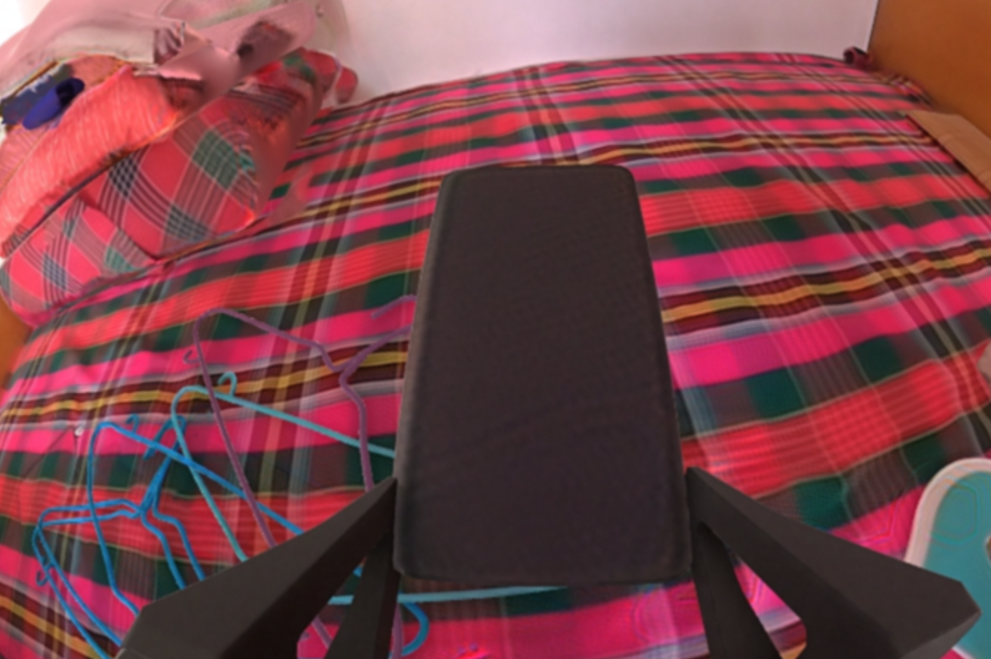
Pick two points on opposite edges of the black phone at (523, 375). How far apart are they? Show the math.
True span ≈ 7.4 cm
Edge pixels: (404, 375), (671, 375)
Span in pixels = 671 - 404 = 267 px
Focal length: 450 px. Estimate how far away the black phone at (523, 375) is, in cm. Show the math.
Depth = focal length · true span / span in pixels = 450 · 7.4 / 267 = 12.5 cm
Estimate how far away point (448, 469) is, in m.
0.11
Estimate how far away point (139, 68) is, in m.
0.30
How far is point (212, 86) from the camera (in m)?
0.42
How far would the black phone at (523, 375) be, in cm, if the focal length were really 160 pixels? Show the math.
Depth = focal length · true span / span in pixels = 160 · 7.4 / 267 = 4.4 cm
